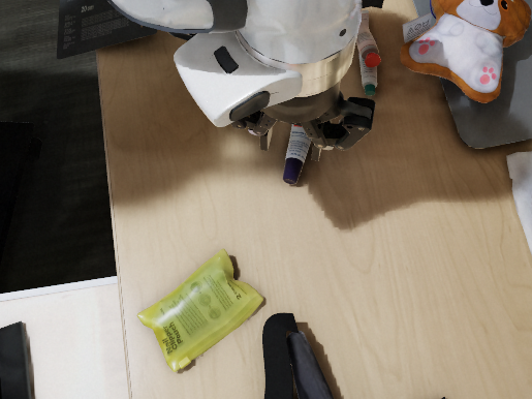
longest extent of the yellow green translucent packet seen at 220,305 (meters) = 0.088
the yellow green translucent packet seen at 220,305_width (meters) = 0.062
